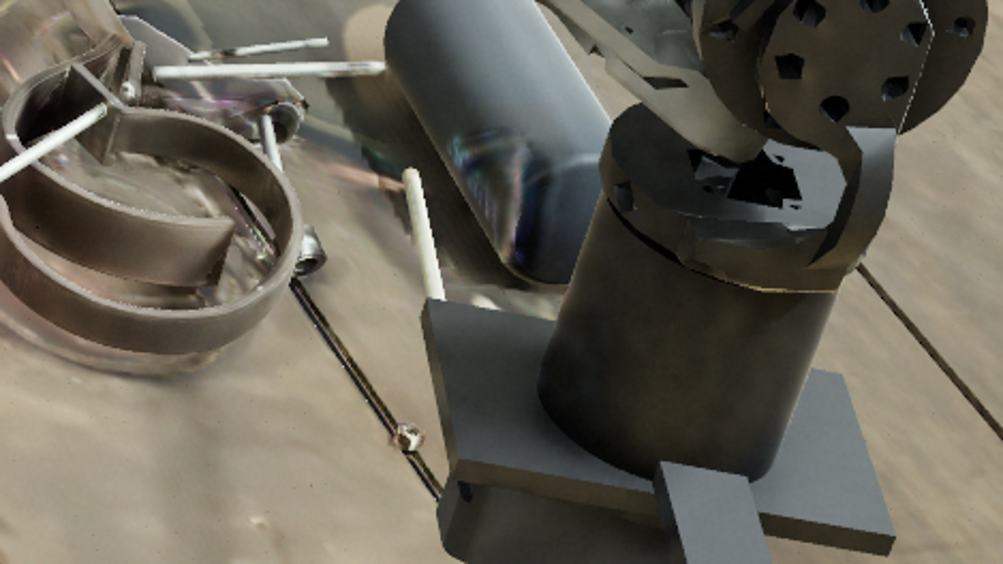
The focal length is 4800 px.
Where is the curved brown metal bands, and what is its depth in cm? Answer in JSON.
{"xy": [116, 52], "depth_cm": 146.9}
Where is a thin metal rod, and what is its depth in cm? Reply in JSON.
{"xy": [174, 75], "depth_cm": 145.1}
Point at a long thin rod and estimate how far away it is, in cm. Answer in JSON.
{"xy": [415, 195], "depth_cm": 134.8}
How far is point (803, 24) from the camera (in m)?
0.998
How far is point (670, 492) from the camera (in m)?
1.032
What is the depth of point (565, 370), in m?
1.069
